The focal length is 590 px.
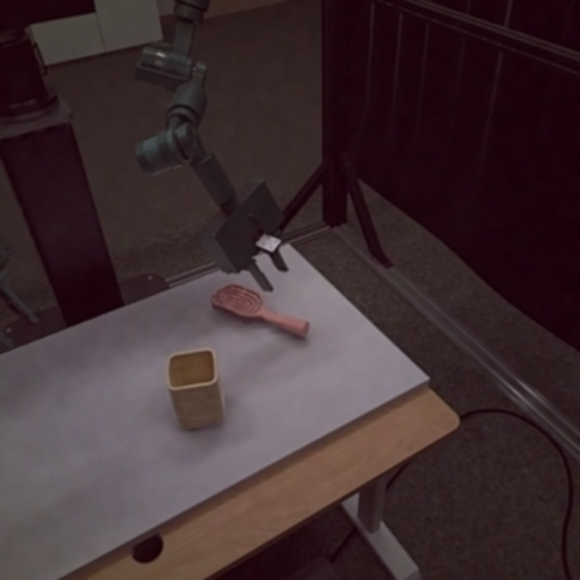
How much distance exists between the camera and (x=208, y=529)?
0.885 meters

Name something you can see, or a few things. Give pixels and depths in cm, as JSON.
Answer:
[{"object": "beige ceramic cup", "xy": [187, 381], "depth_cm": 103.2}, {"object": "pink hairbrush", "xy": [236, 299], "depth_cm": 120.8}]

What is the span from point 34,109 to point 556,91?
1.458m

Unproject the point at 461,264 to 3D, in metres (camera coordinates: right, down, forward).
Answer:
(0.677, -0.100, 2.315)

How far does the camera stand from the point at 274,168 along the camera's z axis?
295.7 cm

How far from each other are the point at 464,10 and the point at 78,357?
1736 millimetres

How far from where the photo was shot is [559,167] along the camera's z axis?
1.834m

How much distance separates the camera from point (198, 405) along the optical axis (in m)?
0.962

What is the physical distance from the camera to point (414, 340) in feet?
6.604

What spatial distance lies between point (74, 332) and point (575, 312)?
1.543m

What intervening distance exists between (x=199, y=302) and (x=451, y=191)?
1438 mm

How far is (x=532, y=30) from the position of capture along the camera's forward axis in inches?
69.65

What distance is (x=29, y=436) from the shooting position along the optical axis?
100.3cm

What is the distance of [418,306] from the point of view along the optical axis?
2113mm

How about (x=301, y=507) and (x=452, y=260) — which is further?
(x=452, y=260)

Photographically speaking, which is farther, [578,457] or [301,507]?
[578,457]

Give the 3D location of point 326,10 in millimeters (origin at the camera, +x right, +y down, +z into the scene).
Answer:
(123, -936, 1966)

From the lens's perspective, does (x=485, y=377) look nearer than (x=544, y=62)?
No
